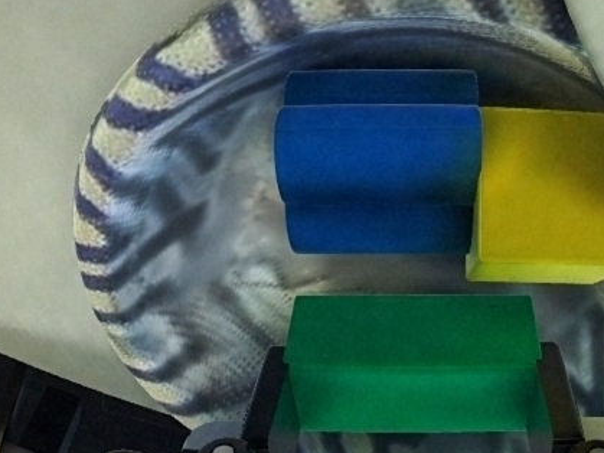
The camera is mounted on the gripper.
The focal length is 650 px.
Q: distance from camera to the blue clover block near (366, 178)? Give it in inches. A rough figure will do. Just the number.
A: 5
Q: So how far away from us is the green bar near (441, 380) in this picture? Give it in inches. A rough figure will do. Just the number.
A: 6
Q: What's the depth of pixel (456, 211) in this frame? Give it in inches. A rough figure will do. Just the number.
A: 5
